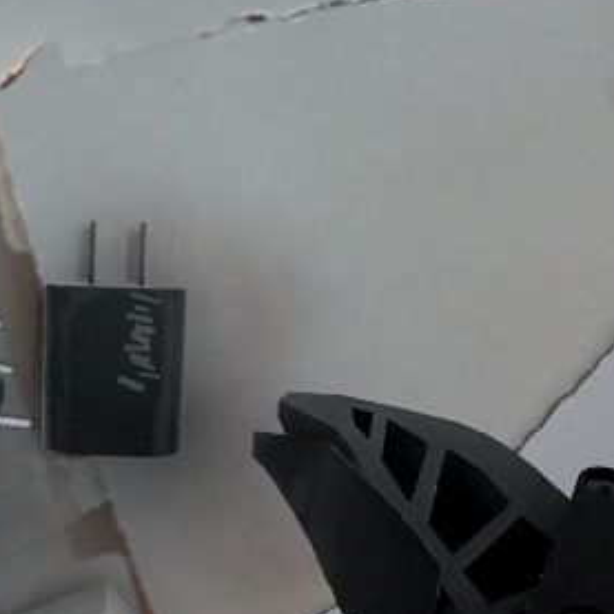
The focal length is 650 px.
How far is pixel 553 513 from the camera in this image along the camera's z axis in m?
0.07

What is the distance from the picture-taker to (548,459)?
0.21 m

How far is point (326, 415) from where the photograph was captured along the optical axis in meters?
0.10

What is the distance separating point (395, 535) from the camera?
0.227 ft

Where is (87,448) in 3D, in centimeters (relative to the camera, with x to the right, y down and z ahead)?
(-5.2, 3.6, 15.1)

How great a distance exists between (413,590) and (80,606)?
0.13m

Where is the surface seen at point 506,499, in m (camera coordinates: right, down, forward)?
(0.026, 0.024, 0.078)

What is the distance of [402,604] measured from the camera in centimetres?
6.7

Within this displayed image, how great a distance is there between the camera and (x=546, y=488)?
79mm

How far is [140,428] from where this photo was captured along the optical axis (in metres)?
0.15

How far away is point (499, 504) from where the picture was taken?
0.260 feet

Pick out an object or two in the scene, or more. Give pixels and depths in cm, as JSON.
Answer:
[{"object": "black charger", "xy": [96, 411], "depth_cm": 15.1}]
